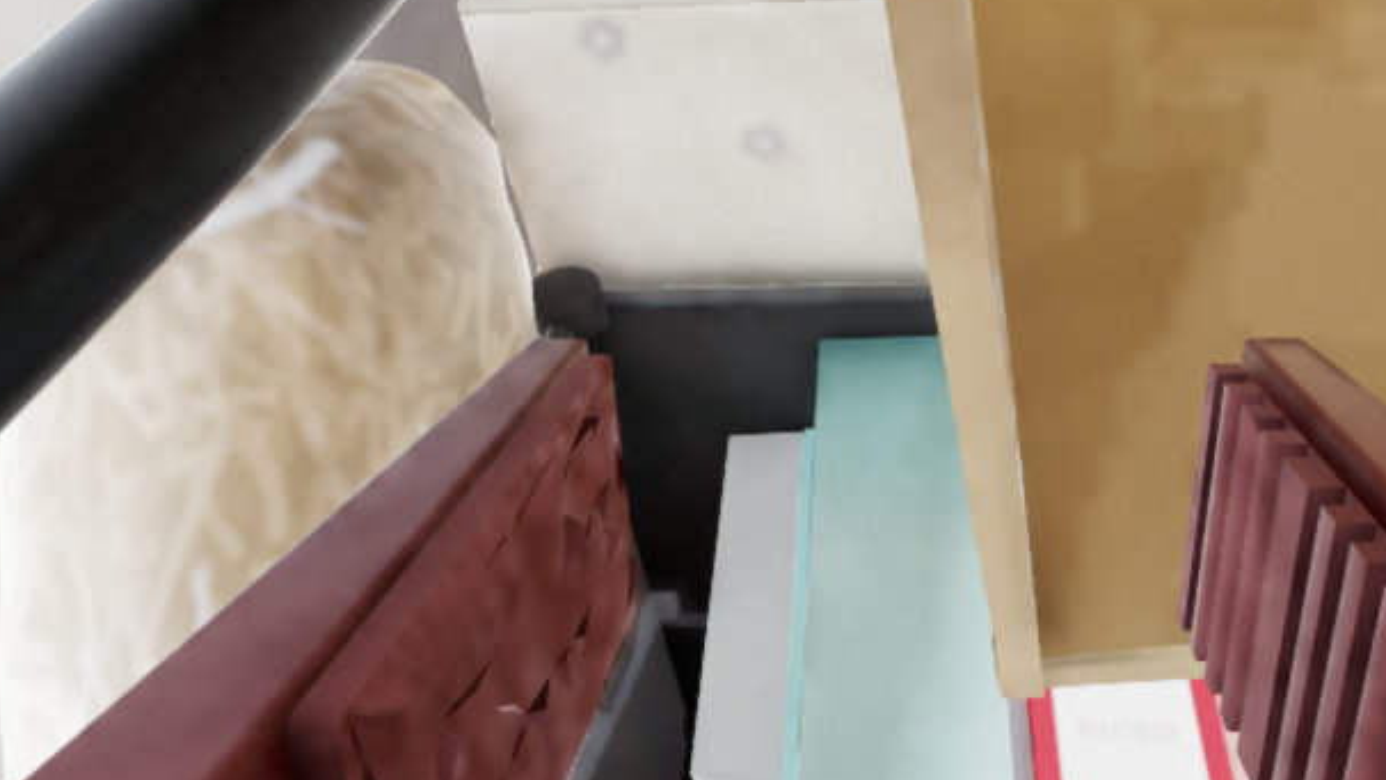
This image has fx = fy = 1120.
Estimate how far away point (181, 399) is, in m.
0.272
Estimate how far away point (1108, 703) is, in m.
0.312
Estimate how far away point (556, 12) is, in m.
0.343
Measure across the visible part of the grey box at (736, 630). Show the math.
Actual span ≈ 3.1 cm
Edge pixels: (706, 629), (791, 634)
Span in the image = √((791 - 706)² + (634 - 629)²) = 85 px
